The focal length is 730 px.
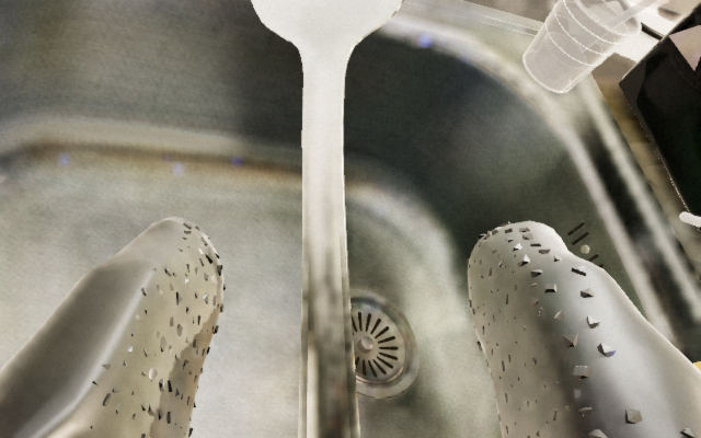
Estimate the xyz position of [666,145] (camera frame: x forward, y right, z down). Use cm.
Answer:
(61.0, 26.5, -6.2)

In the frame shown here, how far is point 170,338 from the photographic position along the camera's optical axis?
0.083 meters

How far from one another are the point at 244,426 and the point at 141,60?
28.2 centimetres

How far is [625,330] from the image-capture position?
7.1 cm

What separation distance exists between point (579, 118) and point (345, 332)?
0.557 m

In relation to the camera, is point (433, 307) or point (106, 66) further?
point (433, 307)

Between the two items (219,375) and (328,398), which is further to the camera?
(219,375)

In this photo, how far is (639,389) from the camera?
6.4cm

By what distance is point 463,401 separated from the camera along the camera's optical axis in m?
0.638

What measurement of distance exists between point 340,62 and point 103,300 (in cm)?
5.2

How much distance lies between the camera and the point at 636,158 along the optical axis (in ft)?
2.020

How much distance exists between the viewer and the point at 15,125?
1.755ft

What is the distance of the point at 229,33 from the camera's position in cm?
53.1

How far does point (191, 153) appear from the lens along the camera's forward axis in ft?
2.065

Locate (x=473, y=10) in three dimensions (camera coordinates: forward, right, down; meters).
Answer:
(0.625, 0.106, -0.180)

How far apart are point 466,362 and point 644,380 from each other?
60.9cm

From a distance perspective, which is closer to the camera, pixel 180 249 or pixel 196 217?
pixel 180 249
